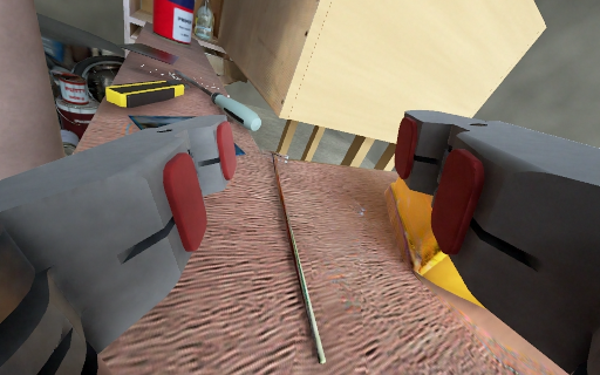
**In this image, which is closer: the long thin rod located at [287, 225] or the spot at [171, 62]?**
the long thin rod located at [287, 225]

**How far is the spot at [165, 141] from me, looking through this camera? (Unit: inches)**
2.9 inches

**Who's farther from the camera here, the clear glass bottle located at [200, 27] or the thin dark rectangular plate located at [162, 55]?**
the clear glass bottle

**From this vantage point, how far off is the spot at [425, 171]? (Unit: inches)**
4.2 inches

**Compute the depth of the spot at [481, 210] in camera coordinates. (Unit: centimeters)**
5.5 centimeters

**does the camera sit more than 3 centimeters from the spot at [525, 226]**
yep

